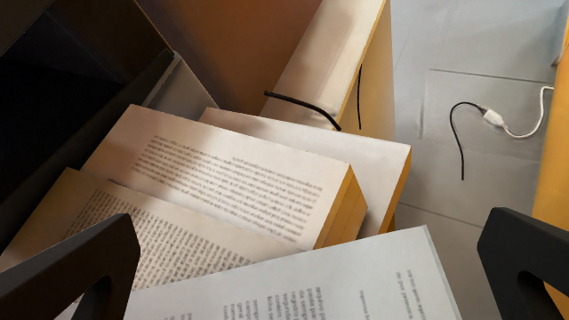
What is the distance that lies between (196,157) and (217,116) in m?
0.140

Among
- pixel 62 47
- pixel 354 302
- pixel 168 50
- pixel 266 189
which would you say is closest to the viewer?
pixel 354 302

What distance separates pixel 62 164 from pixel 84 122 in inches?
1.61

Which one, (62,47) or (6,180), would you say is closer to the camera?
(6,180)

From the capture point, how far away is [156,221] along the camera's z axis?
0.232 metres

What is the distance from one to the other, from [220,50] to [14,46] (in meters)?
0.248

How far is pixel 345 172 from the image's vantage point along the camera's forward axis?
0.214m

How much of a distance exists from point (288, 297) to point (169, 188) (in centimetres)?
12.5

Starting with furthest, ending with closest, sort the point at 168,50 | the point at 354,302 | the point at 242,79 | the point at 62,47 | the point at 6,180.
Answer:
the point at 242,79
the point at 168,50
the point at 62,47
the point at 6,180
the point at 354,302

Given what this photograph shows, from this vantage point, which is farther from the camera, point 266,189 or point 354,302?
point 266,189

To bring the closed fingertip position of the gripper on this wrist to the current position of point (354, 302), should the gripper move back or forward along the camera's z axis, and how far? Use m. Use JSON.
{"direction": "forward", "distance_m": 0.079}

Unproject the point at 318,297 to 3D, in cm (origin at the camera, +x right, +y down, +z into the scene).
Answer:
(1.8, 7.0, 17.2)

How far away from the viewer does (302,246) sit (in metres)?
0.199

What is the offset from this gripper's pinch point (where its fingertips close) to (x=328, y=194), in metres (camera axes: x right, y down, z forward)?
(0.022, 0.004, 0.124)

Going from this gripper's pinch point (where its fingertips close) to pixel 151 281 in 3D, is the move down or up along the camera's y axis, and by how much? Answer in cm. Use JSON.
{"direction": "down", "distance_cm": 5.8}

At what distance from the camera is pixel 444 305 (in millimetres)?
152

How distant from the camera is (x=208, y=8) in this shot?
47.0cm

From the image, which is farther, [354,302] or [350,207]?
[350,207]

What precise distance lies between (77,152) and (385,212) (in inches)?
10.67

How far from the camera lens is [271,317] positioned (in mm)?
175

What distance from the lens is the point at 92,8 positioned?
0.280 meters

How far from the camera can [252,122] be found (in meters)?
0.366

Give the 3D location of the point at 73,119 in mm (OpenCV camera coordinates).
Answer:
(-193, -37, 306)

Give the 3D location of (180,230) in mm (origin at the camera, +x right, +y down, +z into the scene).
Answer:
(-69, 47, 223)

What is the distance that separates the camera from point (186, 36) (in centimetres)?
45.9

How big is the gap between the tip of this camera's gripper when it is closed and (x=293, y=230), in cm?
12.2

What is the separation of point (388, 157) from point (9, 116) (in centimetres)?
37.2
